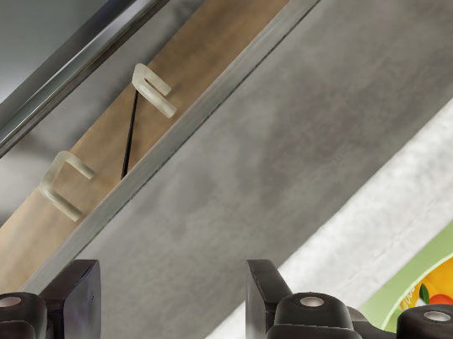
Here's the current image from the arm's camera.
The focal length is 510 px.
[request] does the gripper's pointing line pass within 1 inch of the spot at pixel 253,63
[reply] no
[request] Measure the sideways offset of the spot at pixel 44,57 from the jaws.
[reply] Around 2.1 inches to the left.
[request] To center the spot at pixel 153,239 on the gripper's axis, what sideways and vertical motion is required?
[reply] About 0.3 inches to the left and 0.2 inches up.
[request] How far must the end effector move forward until its tips are level with the spot at pixel 44,57?
[reply] 2.6 inches along the approach axis.
